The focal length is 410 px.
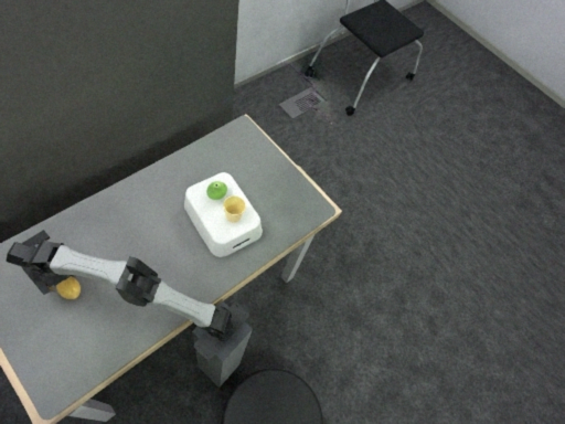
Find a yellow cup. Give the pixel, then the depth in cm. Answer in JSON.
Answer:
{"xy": [236, 209], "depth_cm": 144.4}

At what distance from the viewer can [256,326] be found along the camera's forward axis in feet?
7.020

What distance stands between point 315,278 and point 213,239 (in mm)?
1059

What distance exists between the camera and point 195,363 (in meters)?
2.007

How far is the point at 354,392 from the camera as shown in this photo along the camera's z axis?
2.055 metres

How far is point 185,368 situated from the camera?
1991 millimetres

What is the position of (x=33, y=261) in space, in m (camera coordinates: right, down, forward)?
(-0.625, 0.123, 1.024)

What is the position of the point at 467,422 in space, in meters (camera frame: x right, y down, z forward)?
(0.938, 1.067, 2.067)

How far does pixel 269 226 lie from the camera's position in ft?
5.085

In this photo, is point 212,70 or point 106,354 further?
point 212,70

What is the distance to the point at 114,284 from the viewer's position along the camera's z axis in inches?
40.45

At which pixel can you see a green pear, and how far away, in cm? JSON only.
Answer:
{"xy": [219, 187], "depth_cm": 139.2}

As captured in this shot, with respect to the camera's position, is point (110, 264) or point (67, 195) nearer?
point (110, 264)

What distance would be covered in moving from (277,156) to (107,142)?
27.08 inches

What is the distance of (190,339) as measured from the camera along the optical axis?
2.058 meters

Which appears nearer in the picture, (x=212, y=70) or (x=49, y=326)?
(x=49, y=326)

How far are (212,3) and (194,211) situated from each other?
2.478 feet

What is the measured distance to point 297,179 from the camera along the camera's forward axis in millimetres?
1674

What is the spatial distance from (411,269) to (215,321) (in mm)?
1559
